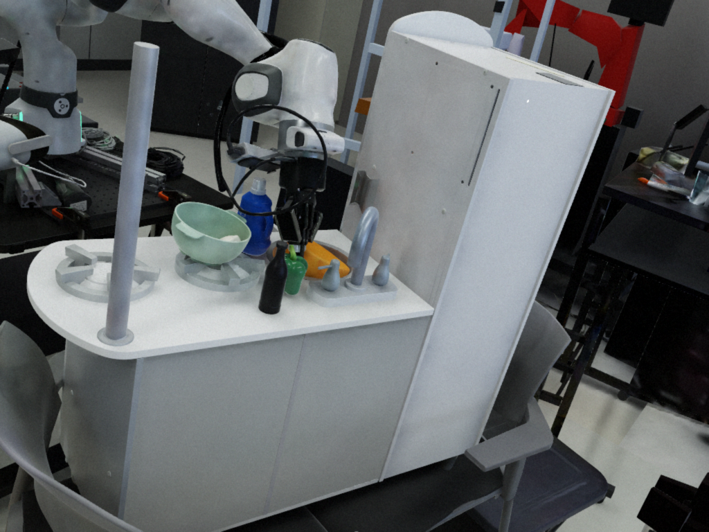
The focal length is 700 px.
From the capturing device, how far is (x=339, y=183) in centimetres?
301.0

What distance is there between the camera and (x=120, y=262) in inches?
31.85

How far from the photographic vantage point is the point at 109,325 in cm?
84.5

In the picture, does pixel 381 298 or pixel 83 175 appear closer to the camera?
pixel 381 298

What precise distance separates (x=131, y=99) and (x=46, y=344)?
5.610ft

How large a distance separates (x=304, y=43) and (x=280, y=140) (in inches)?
5.98

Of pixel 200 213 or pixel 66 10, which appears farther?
pixel 66 10

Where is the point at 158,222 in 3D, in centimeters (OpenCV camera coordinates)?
(-44.1, -9.8, 157.9)

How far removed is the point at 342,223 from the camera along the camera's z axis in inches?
53.08

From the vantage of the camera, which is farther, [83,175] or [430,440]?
[83,175]

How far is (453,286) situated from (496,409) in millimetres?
452

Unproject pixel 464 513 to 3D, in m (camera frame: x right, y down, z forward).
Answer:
(0.263, 0.593, 1.676)

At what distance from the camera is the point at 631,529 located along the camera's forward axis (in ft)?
6.86

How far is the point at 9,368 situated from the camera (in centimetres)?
97.7

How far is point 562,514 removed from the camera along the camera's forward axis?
1.66m

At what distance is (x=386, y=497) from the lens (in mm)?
1339

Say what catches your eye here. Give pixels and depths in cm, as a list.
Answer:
- tap knob (383, 267): 112.4 cm
- green bowl (198, 234): 98.8 cm
- white panel (433, 23): 123.4 cm
- tap spout (365, 224): 99.1 cm
- dark bottle (276, 278): 97.7 cm

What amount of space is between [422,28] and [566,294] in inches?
41.33
